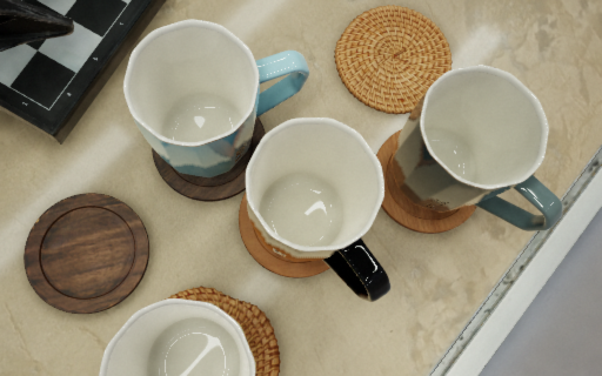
Estimate the light blue cup located at x=211, y=125's real width, not how big it looks in the image. [centimetres] Write numbers in words. Nine centimetres.
Confirm or deny: the gray cup located at x=440, y=162 is wider than 20 centimetres. Return a boolean. False
Give your best guess for how wide the dark brown wooden coaster located at x=89, y=232 is. [centimetres] Write numbers in words. Nine centimetres.
I want to know how far the gray cup located at x=440, y=162 is from the camera. [centimetres] Write numbers in words. Thirty-five centimetres.
